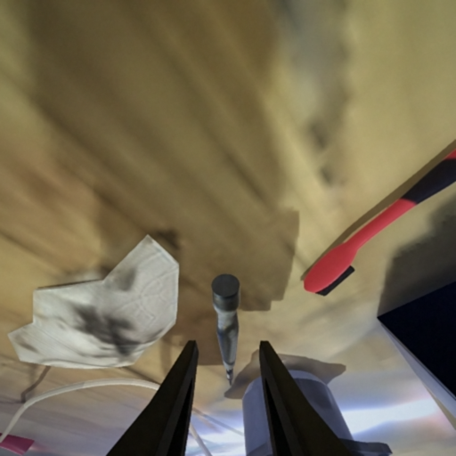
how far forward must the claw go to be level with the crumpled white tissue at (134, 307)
Around 0.011m forward.
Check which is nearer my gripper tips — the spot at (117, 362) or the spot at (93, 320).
The spot at (93, 320), it's closer.
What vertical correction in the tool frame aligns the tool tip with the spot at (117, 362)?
In the gripper's own frame, the vertical correction needed to align with the spot at (117, 362) is 0.050m down.
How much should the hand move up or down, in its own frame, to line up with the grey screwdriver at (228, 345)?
The up/down move of the end effector in its own frame that lines it up with the grey screwdriver at (228, 345) is 0.014m down.
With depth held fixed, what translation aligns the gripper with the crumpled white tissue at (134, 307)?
Move 0.060m left and 0.018m up to align with the crumpled white tissue at (134, 307).
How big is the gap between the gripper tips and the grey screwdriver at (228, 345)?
The grey screwdriver at (228, 345) is 0.018m away.
